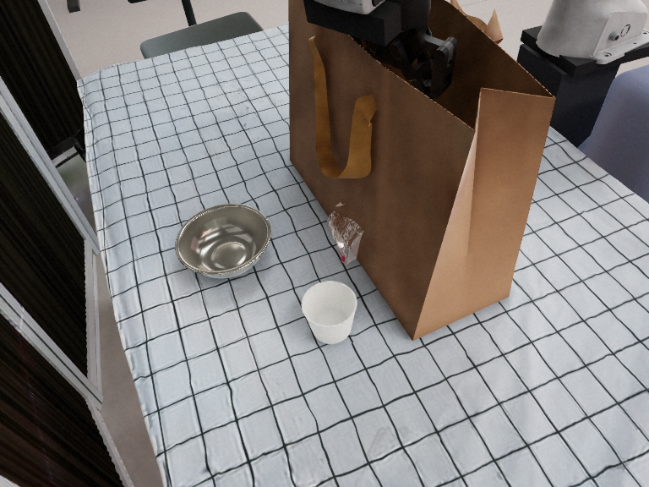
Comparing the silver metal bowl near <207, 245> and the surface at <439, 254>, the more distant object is the silver metal bowl near <207, 245>.
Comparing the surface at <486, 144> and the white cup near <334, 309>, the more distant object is the white cup near <334, 309>.
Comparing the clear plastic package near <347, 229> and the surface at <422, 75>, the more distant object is the clear plastic package near <347, 229>.
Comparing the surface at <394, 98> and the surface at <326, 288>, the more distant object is the surface at <326, 288>.
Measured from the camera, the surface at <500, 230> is fifty-one centimetres away.
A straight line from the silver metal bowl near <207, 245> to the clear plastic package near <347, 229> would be twenty-one centimetres long.
